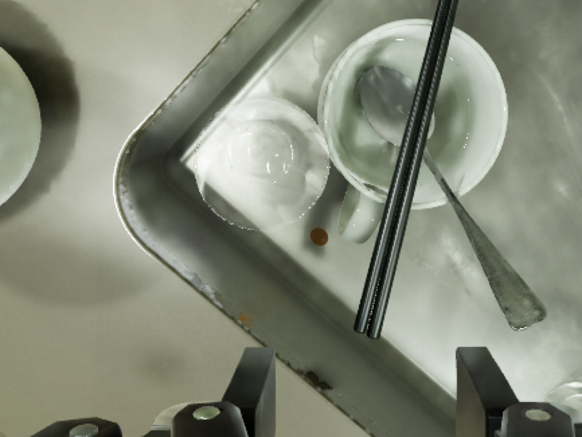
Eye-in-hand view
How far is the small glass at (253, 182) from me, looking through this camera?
44.9 cm
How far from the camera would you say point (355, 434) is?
30.0 cm
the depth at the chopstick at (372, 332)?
40.0 cm
